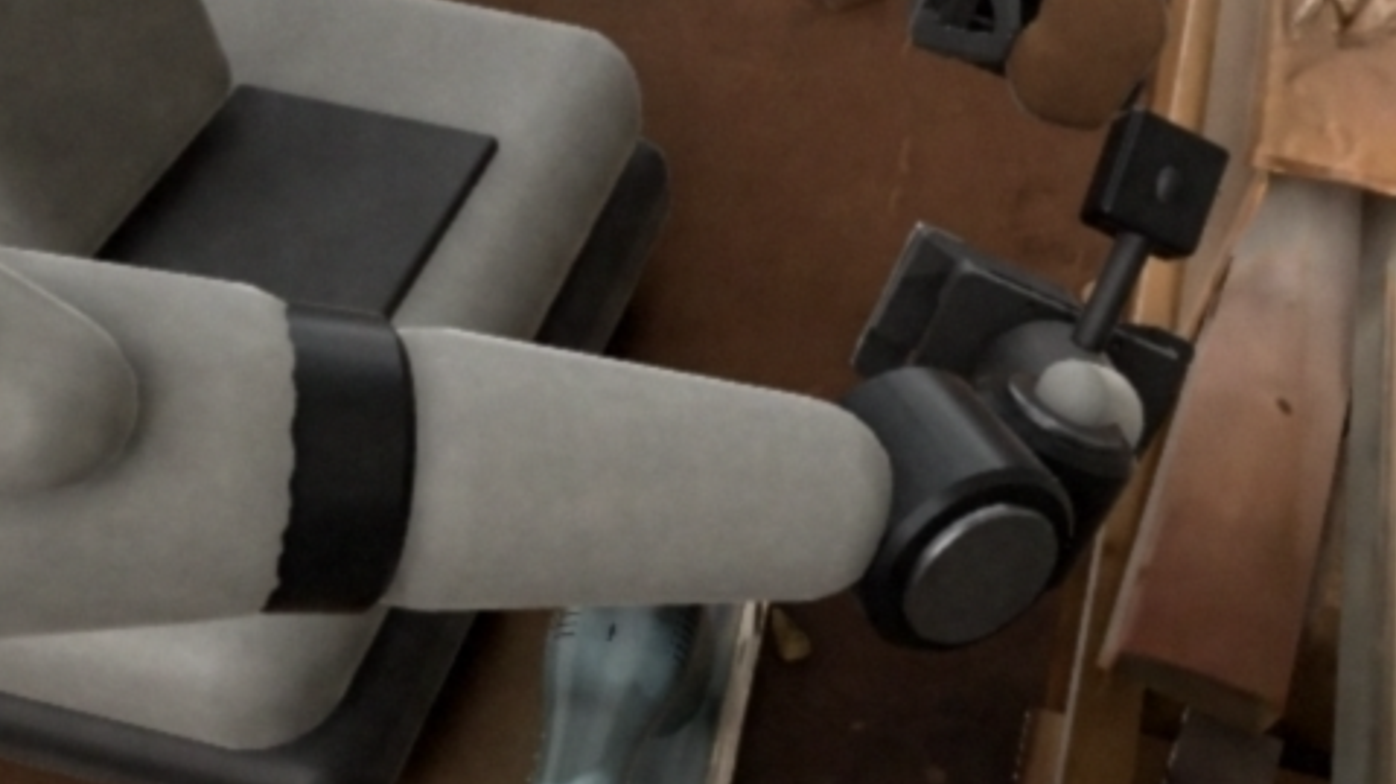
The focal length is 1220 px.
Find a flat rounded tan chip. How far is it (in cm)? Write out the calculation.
Position in the image: (1082, 33)
Edges: (1037, 15), (1147, 72)
Size in the image = sqrt((1147 - 1037)^2 + (72 - 15)^2) = 124 px
Real size: about 5.5 cm
Distance from the camera = focal length * real size / size in the image = 1220 * 5.5 / 124 = 54.1 cm
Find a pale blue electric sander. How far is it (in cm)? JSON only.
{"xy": [674, 718], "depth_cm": 62.8}
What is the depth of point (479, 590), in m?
0.257
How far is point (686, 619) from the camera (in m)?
0.581
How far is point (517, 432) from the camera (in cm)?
24.9
